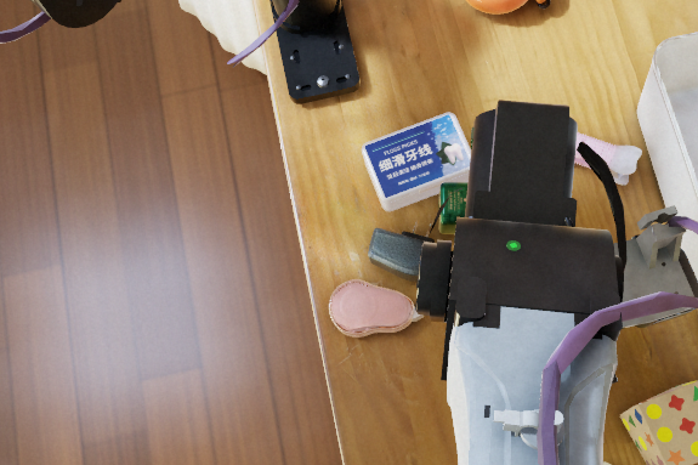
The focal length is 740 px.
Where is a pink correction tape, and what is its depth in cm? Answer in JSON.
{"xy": [370, 301], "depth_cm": 65.3}
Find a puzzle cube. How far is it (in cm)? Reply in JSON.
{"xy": [684, 429], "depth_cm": 57.2}
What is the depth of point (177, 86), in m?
1.58
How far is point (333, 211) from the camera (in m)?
0.69
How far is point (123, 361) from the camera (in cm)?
144.2
